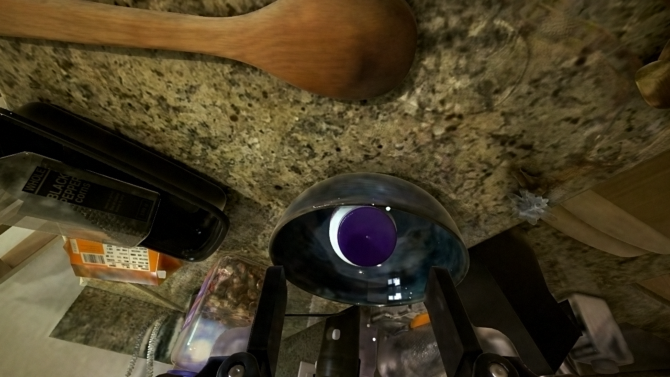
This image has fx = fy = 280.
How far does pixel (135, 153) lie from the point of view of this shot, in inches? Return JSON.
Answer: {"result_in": 10.6}
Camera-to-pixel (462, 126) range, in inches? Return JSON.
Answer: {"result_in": 8.7}
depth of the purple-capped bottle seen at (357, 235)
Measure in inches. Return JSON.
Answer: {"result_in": 7.3}
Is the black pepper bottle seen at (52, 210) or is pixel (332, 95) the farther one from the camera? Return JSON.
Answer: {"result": "black pepper bottle seen at (52, 210)"}
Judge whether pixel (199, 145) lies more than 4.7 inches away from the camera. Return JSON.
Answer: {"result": true}
